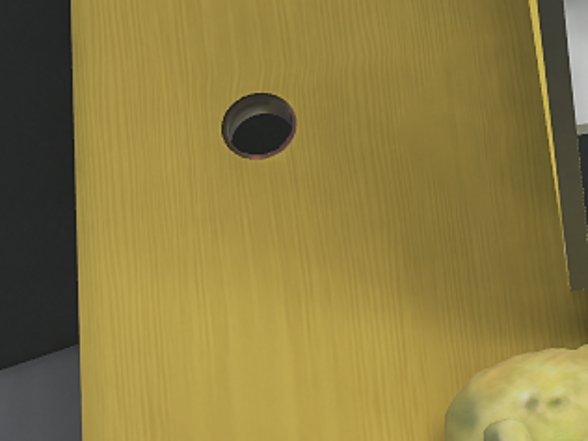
In the comparison between the surface at column 436, row 214 and the surface at column 51, row 185, the closer to the camera is the surface at column 436, row 214.
The distance of the surface at column 209, row 129 from the surface at column 250, row 86 is about 5 centimetres.
In this image, the depth of the surface at column 62, row 127 is roughly 296 centimetres.
